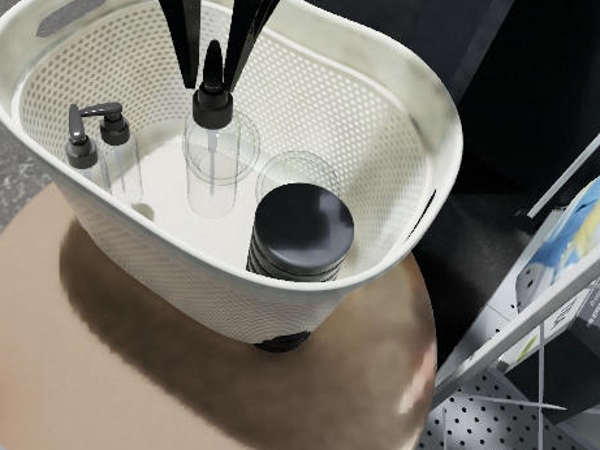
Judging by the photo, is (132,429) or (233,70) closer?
(233,70)

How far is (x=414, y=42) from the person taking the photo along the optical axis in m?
1.057

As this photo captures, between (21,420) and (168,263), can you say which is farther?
(21,420)

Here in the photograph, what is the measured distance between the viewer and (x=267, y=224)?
41.8 cm

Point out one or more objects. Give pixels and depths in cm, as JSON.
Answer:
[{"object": "dark grey lid", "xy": [285, 236], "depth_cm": 41.5}, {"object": "clear pump bottle", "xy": [214, 141], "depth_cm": 37.6}]

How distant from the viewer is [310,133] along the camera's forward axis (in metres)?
0.610

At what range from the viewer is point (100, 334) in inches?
20.96

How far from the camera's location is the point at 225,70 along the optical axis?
1.122ft

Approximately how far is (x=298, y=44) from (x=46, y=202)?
0.321 m

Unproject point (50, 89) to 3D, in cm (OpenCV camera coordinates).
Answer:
(-23.0, -12.5, 50.4)

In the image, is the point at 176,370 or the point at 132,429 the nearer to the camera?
the point at 132,429

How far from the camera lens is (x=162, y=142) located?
2.195 feet

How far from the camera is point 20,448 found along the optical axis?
469mm

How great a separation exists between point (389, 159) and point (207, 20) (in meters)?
0.238

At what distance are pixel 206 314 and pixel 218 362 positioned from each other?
0.065m

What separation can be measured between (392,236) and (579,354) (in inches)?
8.09

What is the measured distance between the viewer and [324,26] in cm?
52.2

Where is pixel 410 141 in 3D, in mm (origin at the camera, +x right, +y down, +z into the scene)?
(103, -78, 517)
